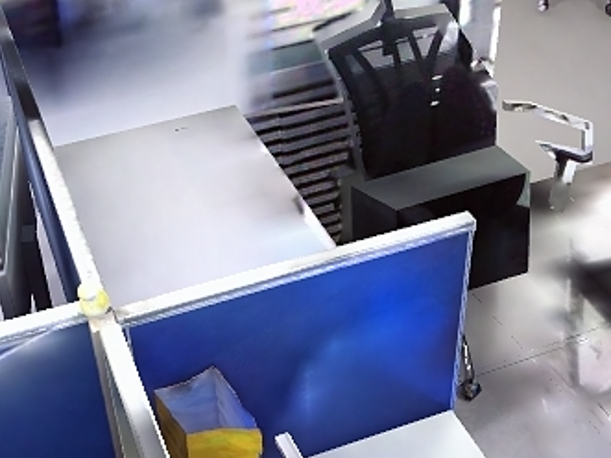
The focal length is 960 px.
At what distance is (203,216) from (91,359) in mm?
900

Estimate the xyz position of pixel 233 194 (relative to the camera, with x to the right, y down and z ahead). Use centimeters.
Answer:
(-18.2, -8.6, 242.7)

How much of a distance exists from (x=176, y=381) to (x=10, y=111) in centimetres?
64.8

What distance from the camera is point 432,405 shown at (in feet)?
6.031

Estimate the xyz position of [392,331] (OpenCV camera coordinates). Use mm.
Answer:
(147, 175, 1669)

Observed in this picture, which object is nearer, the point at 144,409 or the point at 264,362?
the point at 144,409

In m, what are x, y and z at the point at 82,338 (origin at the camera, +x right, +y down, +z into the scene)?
(-0.344, 0.170, 1.459)

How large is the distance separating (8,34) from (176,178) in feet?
1.876

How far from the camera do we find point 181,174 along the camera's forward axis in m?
2.502

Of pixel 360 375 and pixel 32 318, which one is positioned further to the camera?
pixel 360 375

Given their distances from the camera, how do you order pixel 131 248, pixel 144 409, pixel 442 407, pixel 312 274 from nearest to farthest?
pixel 144 409 → pixel 312 274 → pixel 442 407 → pixel 131 248

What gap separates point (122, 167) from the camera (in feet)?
8.312

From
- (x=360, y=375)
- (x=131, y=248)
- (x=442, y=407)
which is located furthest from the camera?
(x=131, y=248)

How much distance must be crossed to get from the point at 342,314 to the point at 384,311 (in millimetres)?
81

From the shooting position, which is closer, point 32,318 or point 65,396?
point 32,318

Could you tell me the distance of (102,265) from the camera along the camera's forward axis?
221.4cm

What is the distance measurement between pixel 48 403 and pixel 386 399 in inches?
24.21

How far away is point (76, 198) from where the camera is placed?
2.424m

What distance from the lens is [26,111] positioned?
1.903 m

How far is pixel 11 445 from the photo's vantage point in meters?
1.530

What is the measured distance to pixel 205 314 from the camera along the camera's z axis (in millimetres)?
1470

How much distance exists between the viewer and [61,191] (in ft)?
5.513

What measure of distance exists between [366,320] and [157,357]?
1.192 feet
